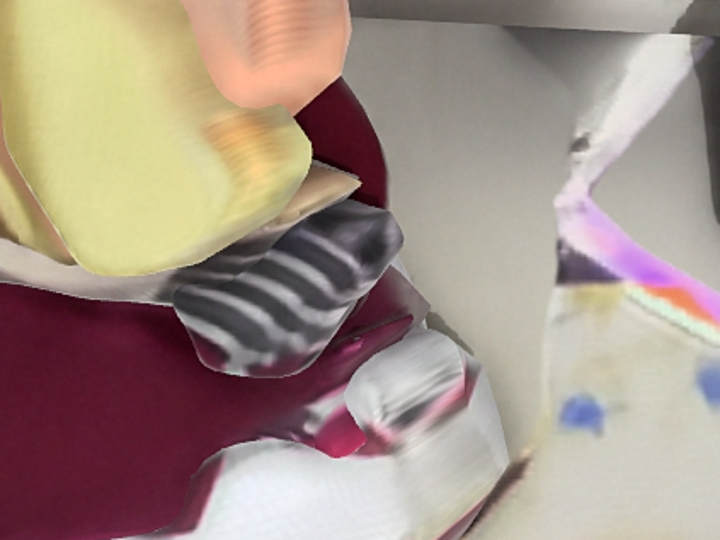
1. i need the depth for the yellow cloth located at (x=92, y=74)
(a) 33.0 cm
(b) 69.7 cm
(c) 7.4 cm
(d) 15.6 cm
d
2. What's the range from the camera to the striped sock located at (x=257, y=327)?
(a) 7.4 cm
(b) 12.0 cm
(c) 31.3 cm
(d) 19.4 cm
d
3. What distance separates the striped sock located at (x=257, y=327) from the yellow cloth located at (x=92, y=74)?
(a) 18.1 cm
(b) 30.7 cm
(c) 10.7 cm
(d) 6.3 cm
d
